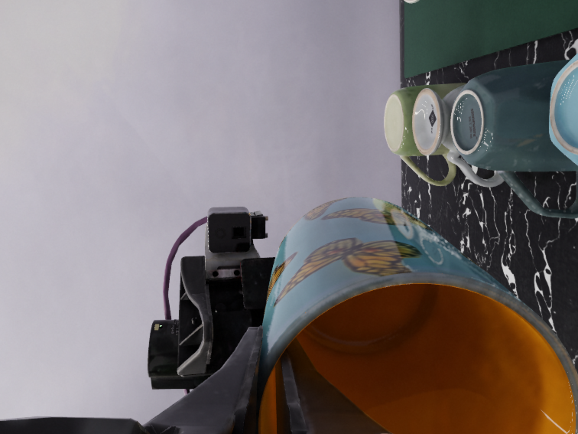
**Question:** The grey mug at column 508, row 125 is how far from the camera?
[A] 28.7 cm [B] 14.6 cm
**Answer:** A

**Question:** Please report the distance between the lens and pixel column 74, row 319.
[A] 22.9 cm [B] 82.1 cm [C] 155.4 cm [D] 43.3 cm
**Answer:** B

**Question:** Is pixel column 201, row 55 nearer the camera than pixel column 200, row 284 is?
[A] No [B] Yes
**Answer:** A

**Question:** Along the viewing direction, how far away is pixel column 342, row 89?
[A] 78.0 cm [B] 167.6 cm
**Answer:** A

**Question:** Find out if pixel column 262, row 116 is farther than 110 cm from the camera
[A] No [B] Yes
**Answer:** A

